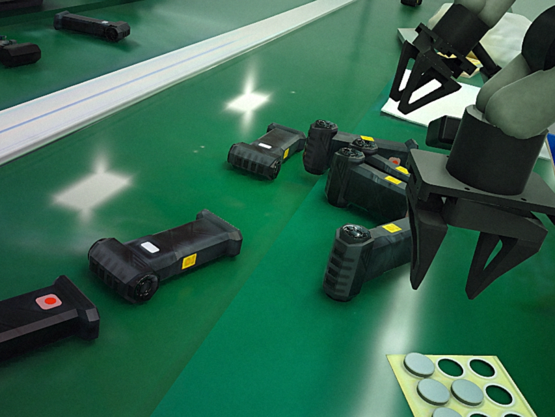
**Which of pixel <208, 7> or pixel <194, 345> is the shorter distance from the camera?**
Pixel <194, 345>

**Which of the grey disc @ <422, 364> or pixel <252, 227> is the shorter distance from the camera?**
The grey disc @ <422, 364>

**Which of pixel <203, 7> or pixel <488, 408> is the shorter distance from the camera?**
Pixel <488, 408>

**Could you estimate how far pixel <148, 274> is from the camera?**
About 0.551 m

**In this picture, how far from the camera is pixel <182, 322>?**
About 0.553 m

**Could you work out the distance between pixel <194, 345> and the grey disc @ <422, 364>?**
About 0.198 m

